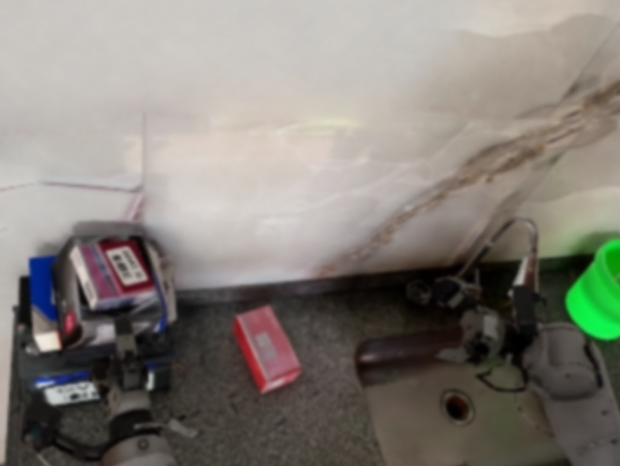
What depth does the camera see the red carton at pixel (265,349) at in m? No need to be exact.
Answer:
1.01
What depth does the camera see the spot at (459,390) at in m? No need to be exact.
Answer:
1.28
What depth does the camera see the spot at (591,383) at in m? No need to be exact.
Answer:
0.87
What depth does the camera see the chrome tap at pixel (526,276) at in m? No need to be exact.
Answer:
0.96
